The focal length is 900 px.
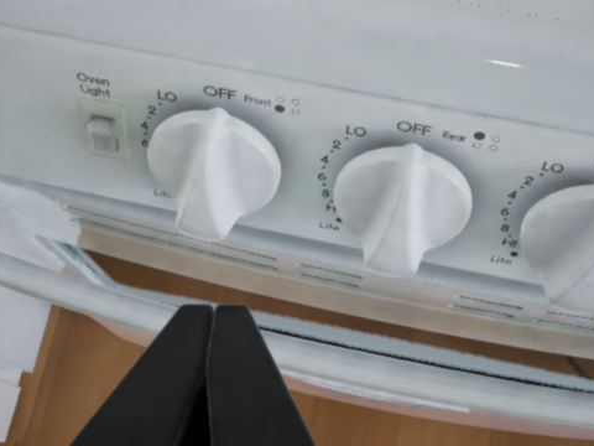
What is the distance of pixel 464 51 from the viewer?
11.45 inches

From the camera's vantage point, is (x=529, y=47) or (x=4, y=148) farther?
(x=4, y=148)

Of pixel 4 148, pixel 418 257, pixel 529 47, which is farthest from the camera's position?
pixel 4 148

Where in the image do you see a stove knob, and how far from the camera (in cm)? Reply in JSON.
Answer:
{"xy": [383, 200], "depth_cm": 32.4}

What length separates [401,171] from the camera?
30.9 centimetres

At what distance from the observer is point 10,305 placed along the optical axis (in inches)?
41.43

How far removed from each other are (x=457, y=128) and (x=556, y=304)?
2.94 inches

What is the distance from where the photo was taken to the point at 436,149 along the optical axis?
32.4 centimetres

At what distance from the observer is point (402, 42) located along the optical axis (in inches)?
11.54

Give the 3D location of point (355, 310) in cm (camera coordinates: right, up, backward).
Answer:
(3.3, -4.9, -50.8)

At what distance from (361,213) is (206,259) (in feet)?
0.52

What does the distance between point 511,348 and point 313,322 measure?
144 mm

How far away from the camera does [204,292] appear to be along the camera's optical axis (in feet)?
2.11

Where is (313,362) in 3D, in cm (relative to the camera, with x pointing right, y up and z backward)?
(0.8, -6.4, -41.4)

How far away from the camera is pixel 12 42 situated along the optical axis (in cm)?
32.6

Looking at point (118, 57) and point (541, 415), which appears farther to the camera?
point (541, 415)

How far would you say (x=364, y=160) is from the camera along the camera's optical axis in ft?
1.04

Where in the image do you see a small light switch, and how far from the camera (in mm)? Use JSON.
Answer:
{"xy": [105, 131], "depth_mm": 343}
